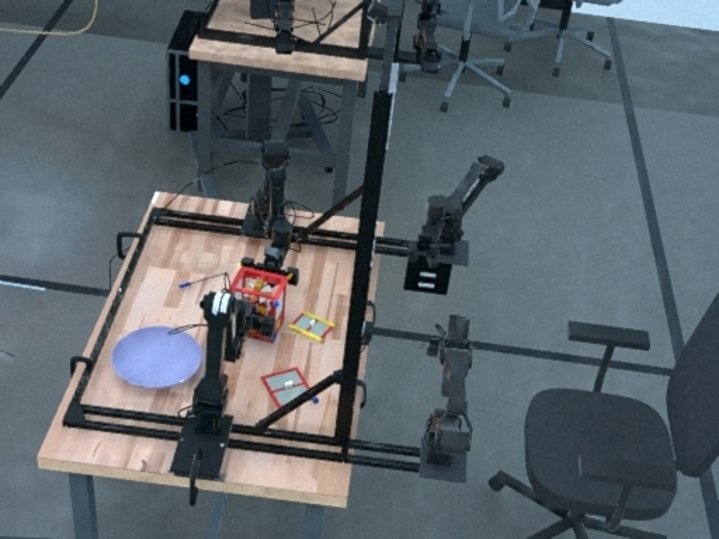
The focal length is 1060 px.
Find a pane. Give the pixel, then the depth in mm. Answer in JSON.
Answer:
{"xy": [311, 330], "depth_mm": 3204}

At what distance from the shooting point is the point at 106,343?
10.115 ft

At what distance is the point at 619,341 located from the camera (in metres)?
3.39

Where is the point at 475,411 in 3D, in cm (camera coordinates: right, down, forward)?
(44.2, 54.4, 405.4)

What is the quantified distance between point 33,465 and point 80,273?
3.467ft

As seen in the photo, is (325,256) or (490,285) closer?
(325,256)

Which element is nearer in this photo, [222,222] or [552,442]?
[552,442]

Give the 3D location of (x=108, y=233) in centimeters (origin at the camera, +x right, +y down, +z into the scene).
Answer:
(-111.0, -15.9, 470.6)

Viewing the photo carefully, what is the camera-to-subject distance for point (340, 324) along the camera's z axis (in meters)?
3.24

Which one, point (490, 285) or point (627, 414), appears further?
point (490, 285)

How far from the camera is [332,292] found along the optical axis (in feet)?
11.02

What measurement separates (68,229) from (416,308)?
62.22 inches

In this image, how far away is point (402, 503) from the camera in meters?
3.67

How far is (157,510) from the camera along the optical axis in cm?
355.3

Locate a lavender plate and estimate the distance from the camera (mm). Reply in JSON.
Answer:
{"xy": [148, 350], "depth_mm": 3068}

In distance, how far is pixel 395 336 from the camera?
4350mm

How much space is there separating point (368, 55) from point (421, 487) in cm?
192.9

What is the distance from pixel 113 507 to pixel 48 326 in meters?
0.96

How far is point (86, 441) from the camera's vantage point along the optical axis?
2786 millimetres
